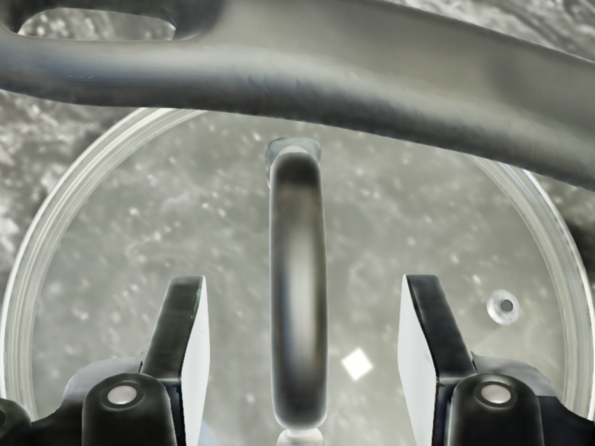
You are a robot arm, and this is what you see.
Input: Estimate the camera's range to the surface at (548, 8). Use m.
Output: 0.263
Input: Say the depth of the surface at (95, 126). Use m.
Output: 0.247
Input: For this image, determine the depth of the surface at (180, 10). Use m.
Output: 0.124
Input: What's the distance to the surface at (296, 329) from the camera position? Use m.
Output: 0.152
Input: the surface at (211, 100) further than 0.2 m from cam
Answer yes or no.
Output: no
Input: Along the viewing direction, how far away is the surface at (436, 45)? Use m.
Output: 0.120
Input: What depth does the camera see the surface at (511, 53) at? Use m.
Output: 0.124
